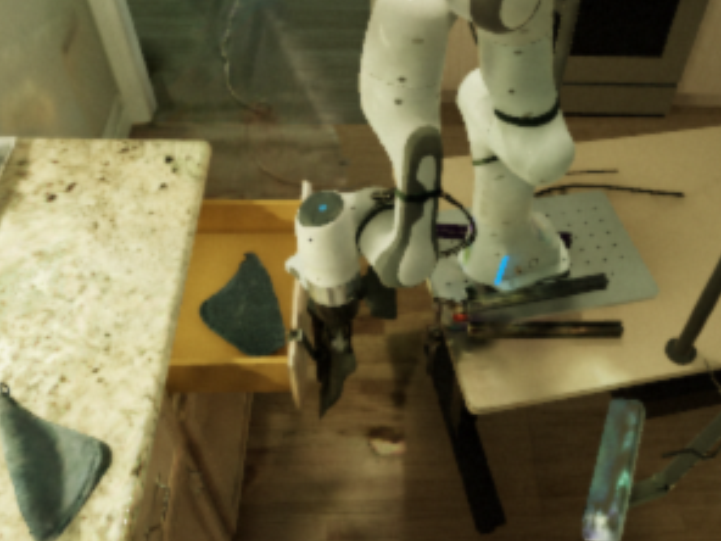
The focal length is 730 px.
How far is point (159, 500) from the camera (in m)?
1.20
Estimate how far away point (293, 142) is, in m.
2.94
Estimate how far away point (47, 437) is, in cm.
106.5
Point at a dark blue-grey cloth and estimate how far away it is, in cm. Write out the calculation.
Position in the image: (249, 300)
Edges: (227, 343), (274, 287)
Apparent span = √((274 − 227)² + (343 − 287)²) = 73 px
Physical span ≈ 14.7 cm
Depth = focal length × physical span ÷ apparent span = 730 × 14.7 ÷ 73 = 147.0 cm
